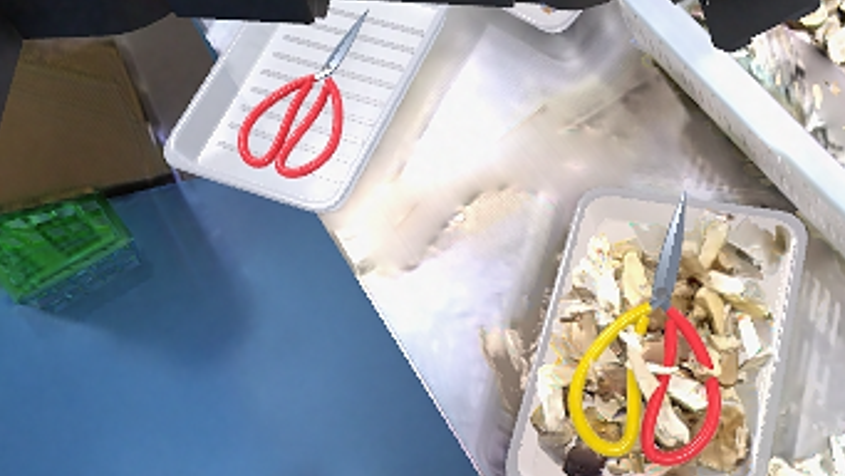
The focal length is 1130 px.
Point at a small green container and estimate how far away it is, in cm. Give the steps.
Pixel: (58, 264)
Edge pixels: (32, 206), (84, 295)
Apparent size = sqrt((84 - 32)^2 + (295 - 206)^2) = 103 px
True size: about 17.4 cm
Depth = focal length * true size / apparent size = 1130 * 17.4 / 103 = 190.9 cm
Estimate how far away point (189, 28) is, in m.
1.861
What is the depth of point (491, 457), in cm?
86.9
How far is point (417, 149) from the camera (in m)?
1.012
